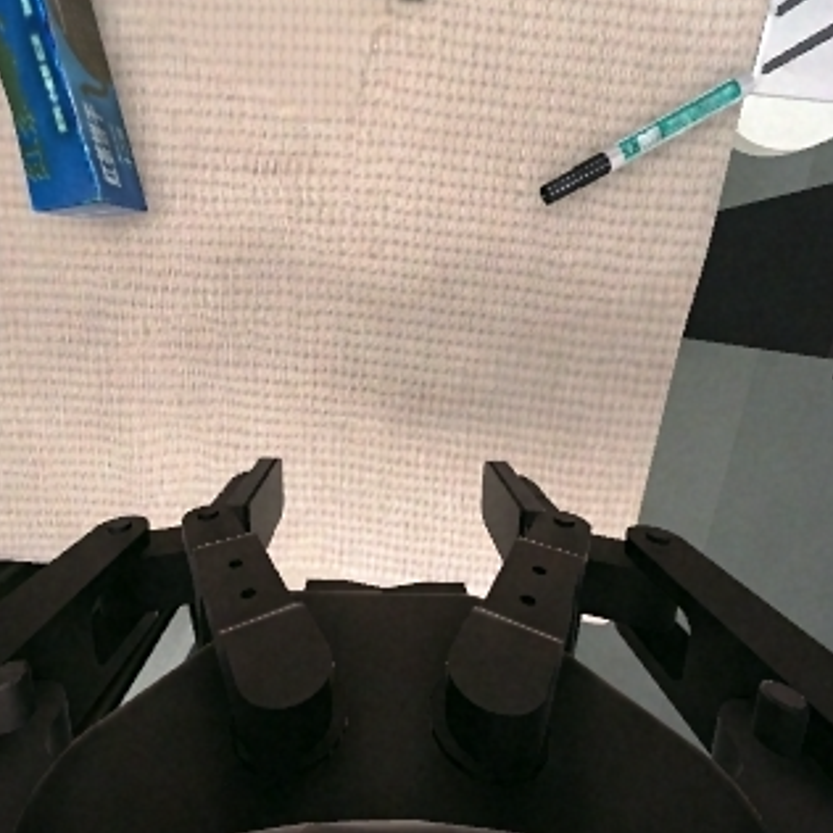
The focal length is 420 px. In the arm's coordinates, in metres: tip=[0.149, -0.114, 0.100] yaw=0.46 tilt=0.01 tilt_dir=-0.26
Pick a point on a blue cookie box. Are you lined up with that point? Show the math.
Blue cookie box: pixel (25, 11)
Going straight down, the gripper lands at: (378, 377)
Offset right in the picture: about -0.209 m
Offset up in the picture: about 0.225 m
Picture right, in the arm's axes = (cos(yaw), sin(yaw)) = (cos(0.46), sin(0.46)) = (0.896, 0.444)
Picture up, in the arm's axes = (-sin(yaw), cos(yaw)) = (-0.444, 0.896)
Move = offset right * picture right + offset up * picture up = -0.209 * (0.896, 0.444) + 0.225 * (-0.444, 0.896) = (-0.287, 0.109) m
Goal = tip + move = (0.149, -0.114) + (-0.287, 0.109) = (-0.138, -0.005) m
Distance to move = sqrt((-0.287)^2 + 0.109^2) = 0.307 m
Lined up (within 0.02 m)? 0.307 >= 0.02, so no
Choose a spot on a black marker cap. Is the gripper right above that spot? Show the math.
Black marker cap: pixel (562, 183)
Going straight down, the gripper lands at: (378, 377)
Offset right in the picture: about 0.126 m
Offset up in the picture: about 0.142 m
Picture right, in the arm's axes = (cos(yaw), sin(yaw)) = (cos(0.46), sin(0.46)) = (0.896, 0.444)
Picture up, in the arm's axes = (-sin(yaw), cos(yaw)) = (-0.444, 0.896)
Move = offset right * picture right + offset up * picture up = 0.126 * (0.896, 0.444) + 0.142 * (-0.444, 0.896) = (0.050, 0.183) m
Goal = tip + move = (0.149, -0.114) + (0.050, 0.183) = (0.199, 0.069) m
Distance to move = sqrt(0.050^2 + 0.183^2) = 0.190 m
Lined up (within 0.02 m)? 0.190 >= 0.02, so no
